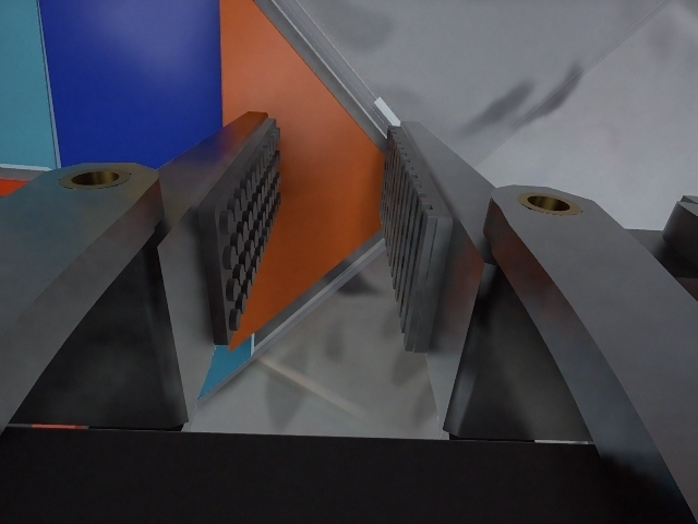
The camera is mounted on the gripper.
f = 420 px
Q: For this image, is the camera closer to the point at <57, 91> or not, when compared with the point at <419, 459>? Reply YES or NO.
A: NO
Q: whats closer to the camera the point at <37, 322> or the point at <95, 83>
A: the point at <37, 322>
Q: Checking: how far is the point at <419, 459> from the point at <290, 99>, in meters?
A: 0.097 meters
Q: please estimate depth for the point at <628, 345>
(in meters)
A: 0.023 meters
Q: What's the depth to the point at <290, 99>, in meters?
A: 0.103 meters
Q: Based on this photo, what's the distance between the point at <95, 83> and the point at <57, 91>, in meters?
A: 0.010 meters
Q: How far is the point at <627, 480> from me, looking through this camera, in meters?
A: 0.019 meters
